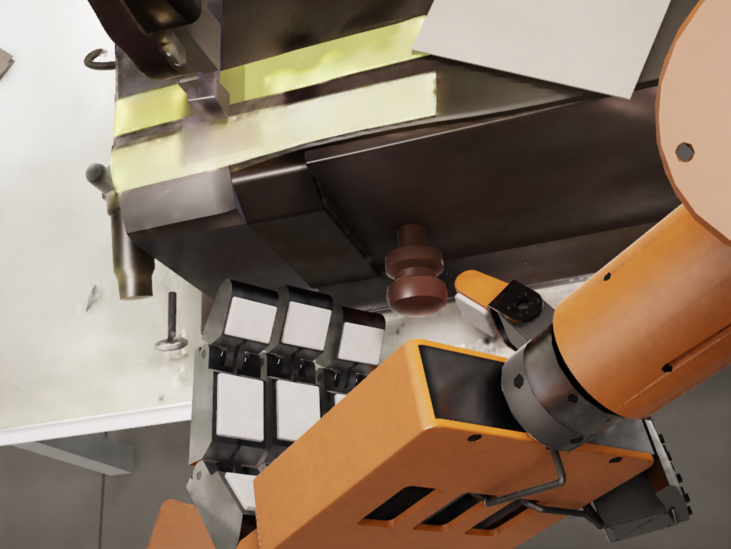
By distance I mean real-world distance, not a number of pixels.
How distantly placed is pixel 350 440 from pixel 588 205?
233 millimetres

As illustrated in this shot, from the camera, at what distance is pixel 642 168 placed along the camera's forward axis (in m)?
0.492

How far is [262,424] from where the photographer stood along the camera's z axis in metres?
0.486

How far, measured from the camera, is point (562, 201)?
518 mm

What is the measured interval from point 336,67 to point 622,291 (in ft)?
0.759

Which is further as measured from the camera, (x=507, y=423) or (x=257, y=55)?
(x=257, y=55)

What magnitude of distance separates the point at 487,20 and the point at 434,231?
0.420 ft

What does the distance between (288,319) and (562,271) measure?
16.2 cm

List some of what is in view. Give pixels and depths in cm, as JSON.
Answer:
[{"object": "reddish-brown knob", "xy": [411, 261], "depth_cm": 51.7}]

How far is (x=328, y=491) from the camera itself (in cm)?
36.1

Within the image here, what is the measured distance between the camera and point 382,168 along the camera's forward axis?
481mm

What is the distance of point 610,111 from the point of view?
1.470ft

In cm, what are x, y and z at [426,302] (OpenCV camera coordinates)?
(3.3, 1.5, 51.3)

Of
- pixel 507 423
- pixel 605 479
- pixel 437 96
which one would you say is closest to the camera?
pixel 507 423

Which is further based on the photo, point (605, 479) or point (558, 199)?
point (558, 199)

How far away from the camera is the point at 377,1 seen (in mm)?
492

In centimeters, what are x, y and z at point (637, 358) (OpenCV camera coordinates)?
(8.7, 2.7, 30.4)

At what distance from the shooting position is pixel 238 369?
0.500m
